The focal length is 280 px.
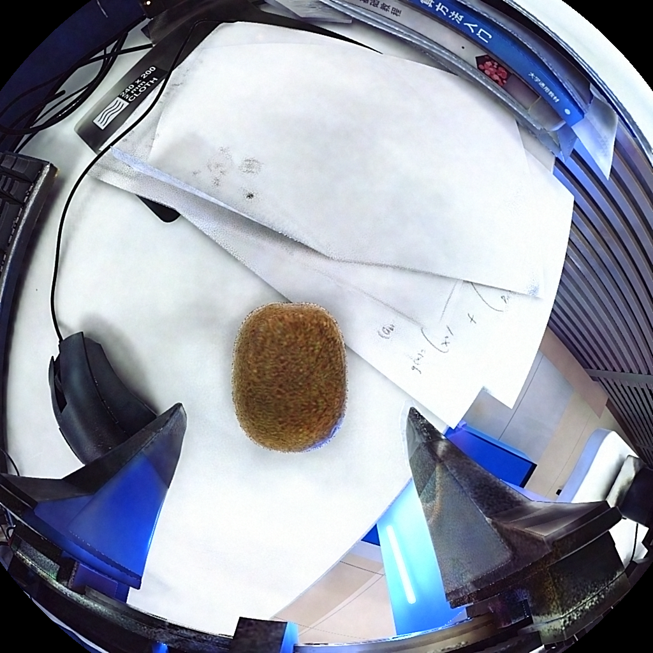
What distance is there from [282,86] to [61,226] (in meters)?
0.198

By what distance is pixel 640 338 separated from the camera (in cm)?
50.1

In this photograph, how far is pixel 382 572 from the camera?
2.870ft

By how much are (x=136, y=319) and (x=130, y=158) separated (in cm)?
9.8

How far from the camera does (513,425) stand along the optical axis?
92.1 cm

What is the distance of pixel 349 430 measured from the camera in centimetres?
15.3

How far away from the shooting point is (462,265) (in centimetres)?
15.5

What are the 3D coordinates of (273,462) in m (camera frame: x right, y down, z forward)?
(-0.032, 0.081, 0.150)

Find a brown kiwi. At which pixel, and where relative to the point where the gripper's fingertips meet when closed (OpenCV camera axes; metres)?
(272, 397), offset (-0.005, -0.010, -0.005)

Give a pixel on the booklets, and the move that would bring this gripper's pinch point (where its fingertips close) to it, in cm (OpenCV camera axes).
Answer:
(403, 33), offset (8.7, -31.2, 4.5)

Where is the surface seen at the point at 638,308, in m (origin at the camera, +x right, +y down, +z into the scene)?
(0.938, -0.055, 0.446)

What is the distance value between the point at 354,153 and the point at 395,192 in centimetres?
3.7

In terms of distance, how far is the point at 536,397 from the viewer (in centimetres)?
93.0

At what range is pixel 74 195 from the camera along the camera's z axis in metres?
0.147

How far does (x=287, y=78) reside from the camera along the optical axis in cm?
15.2

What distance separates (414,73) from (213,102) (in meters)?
0.169

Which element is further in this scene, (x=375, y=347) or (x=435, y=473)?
(x=375, y=347)

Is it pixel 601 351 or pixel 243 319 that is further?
pixel 601 351

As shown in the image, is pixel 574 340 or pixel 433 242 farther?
pixel 574 340

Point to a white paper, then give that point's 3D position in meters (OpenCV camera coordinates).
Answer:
[467,204], at (0.095, -0.082, 0.158)
